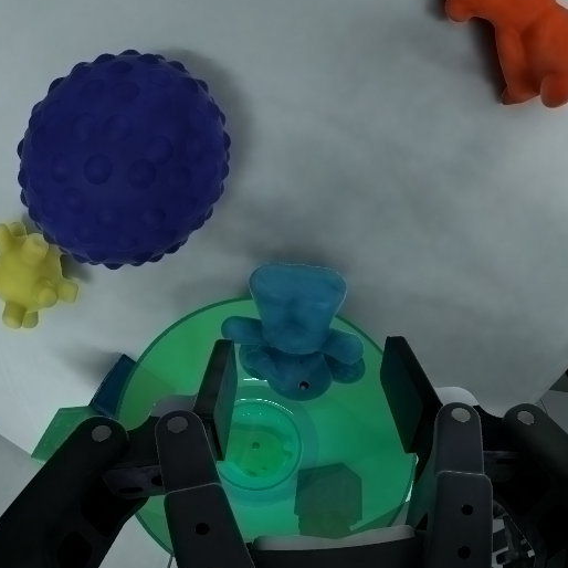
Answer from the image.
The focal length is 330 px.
* **range to the yellow spiky toy at x=41, y=277:** 15.9 cm
* **depth to the spot at x=97, y=115:** 7.1 cm
* **farthest of the purple ball at x=158, y=140 and the spot at x=390, y=41:** The spot at x=390, y=41
* **depth to the spot at x=54, y=445:** 17.6 cm
* **estimated depth of the blue elephant toy at x=285, y=297:** 14.5 cm
* **nearer item, the spot at x=433, y=288 vs the spot at x=115, y=403:** The spot at x=433, y=288
* **which farther the spot at x=486, y=351 or the spot at x=65, y=98:** The spot at x=486, y=351
* **the spot at x=97, y=115 → the purple ball at x=158, y=140 length:** 2.0 cm
